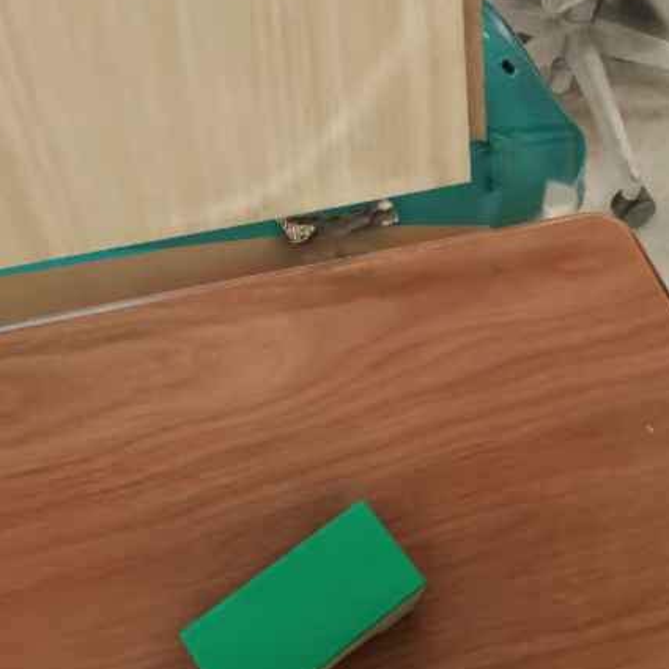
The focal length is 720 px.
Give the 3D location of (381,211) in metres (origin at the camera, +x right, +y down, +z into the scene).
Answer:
(0.021, -0.056, 0.324)

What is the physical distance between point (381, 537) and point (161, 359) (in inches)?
4.33

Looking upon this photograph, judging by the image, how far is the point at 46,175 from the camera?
0.296 m

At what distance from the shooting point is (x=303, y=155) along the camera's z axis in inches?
12.16

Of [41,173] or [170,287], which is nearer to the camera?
[41,173]

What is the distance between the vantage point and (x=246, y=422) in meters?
0.249

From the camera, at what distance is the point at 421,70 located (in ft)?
0.987

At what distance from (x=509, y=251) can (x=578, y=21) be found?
1.124 meters

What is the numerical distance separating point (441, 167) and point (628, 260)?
0.091 metres

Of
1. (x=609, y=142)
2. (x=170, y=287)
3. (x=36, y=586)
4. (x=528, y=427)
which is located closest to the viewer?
(x=36, y=586)

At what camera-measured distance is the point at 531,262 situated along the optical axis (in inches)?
11.12

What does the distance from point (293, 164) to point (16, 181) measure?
0.114 m

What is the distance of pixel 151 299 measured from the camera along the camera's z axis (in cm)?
27.7

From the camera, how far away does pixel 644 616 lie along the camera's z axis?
0.699 feet

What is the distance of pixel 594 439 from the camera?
24.3cm

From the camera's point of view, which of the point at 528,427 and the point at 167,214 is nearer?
the point at 528,427

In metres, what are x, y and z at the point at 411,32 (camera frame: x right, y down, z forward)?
(0.032, -0.125, 0.293)
